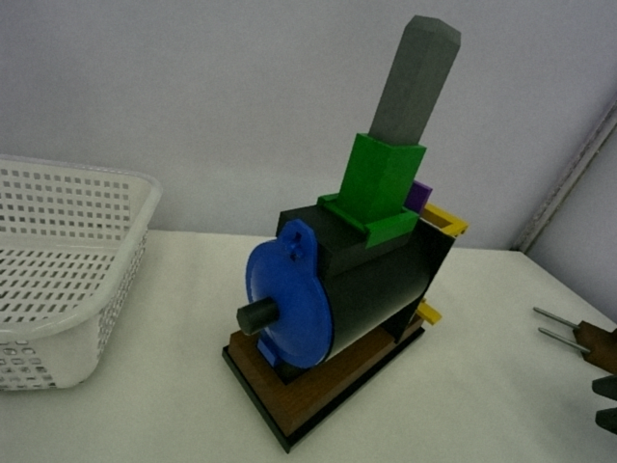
Out of the spot at [49, 338] and the flue located at [424, 51], closest to the camera is the flue located at [424, 51].
The z-distance from the camera to the white plastic basket located at [67, 343] is 23 centimeters.
The range from the camera to the spot at [33, 420] is 25 centimeters.
The flue located at [424, 51] lies at a distance from the sleeve located at [368, 166] of about 7 centimeters.
In camera coordinates, the black cylinder located at [370, 324] has a depth of 24 centimeters.
As for the spot at [163, 373] and the sleeve located at [368, 166], the farther away is the spot at [163, 373].
